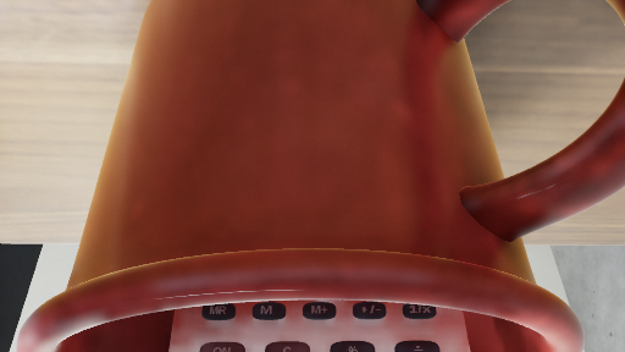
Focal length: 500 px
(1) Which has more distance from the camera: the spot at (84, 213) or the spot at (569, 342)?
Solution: spot at (84, 213)
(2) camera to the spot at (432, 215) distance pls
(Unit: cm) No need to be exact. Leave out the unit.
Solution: 6
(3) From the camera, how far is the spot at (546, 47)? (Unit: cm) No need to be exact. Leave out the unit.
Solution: 13
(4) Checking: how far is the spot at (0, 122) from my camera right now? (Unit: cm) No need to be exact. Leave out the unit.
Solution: 15
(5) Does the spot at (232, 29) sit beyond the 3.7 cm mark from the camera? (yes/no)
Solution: yes
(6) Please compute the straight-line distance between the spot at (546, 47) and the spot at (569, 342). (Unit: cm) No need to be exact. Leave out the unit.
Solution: 9
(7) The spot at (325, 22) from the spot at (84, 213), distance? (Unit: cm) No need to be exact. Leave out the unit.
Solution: 15
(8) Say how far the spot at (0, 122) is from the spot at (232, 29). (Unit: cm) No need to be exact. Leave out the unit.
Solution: 11
